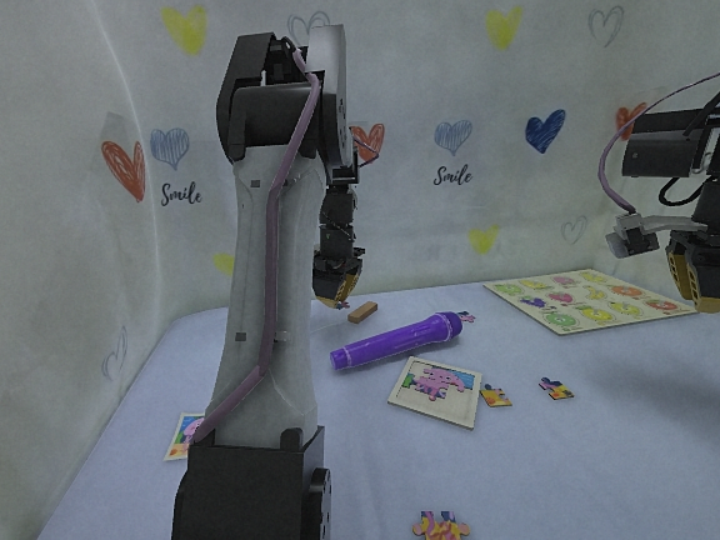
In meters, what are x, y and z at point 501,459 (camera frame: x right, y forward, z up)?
(0.152, 0.358, -0.207)

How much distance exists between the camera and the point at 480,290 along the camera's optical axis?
762 mm

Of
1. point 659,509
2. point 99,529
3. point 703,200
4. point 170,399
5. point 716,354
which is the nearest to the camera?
point 99,529

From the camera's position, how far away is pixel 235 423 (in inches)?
6.98

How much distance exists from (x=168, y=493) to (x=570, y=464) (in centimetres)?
42.8

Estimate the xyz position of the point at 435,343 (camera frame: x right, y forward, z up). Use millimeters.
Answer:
(128, 567, -128)

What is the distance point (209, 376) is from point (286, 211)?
402mm

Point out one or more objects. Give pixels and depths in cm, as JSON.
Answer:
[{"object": "fruit puzzle board", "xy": [618, 323], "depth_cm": 60.3}, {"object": "purple toy microphone", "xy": [339, 359], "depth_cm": 48.5}]

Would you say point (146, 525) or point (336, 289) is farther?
point (336, 289)

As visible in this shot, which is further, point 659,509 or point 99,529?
point 659,509

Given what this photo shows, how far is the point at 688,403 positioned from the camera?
1.417 ft

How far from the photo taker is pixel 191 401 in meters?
0.441

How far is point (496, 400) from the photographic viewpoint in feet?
1.426

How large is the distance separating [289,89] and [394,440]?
14.93 inches

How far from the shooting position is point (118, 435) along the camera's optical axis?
0.388 m

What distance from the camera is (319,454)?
8.20 inches

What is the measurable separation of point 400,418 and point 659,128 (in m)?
0.453

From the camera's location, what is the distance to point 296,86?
9.01 inches
